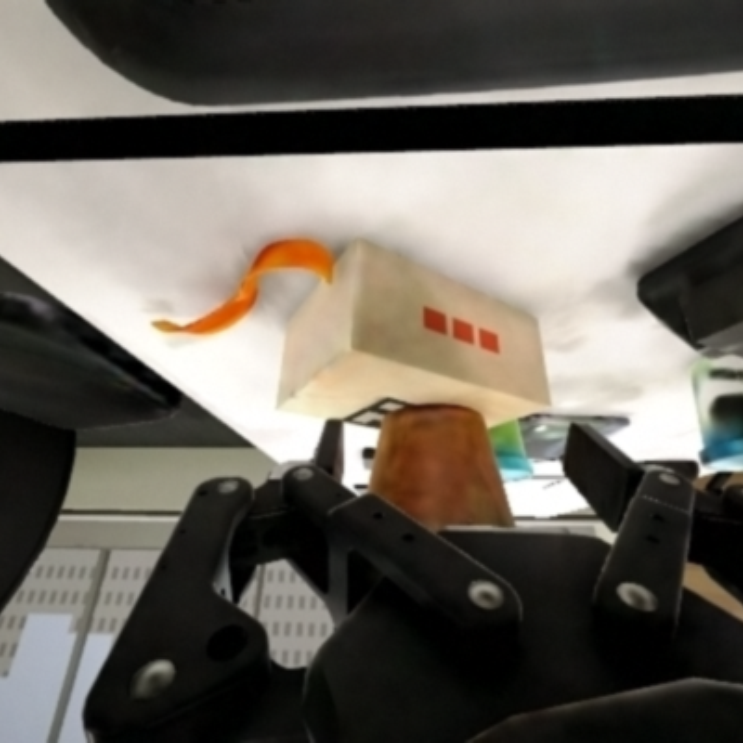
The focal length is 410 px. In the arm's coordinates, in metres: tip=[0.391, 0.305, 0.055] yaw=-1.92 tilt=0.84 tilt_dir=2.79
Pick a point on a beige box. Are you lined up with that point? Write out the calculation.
Beige box: pixel (424, 327)
Where the gripper would land if lowered vertically: (440, 253)
Error right in the image ≈ -0.008 m
Error up in the image ≈ -0.009 m
Image right, in the arm's axes = (cos(yaw), sin(yaw)) = (cos(-1.92), sin(-1.92)) = (-0.342, -0.940)
Image up, in the arm's axes = (-sin(yaw), cos(yaw)) = (0.940, -0.342)
Move = error right × image right + error up × image up = -0.008 × (-0.342, -0.940) + (-0.009) × (0.940, -0.342) = (-0.006, 0.011) m
Target = tip + move = (0.391, 0.305) + (-0.006, 0.011) = (0.385, 0.316) m
Length of the move = √((-0.006)² + 0.011²) = 0.013 m
Lined up (within 0.02 m)? 0.013 < 0.02, so yes
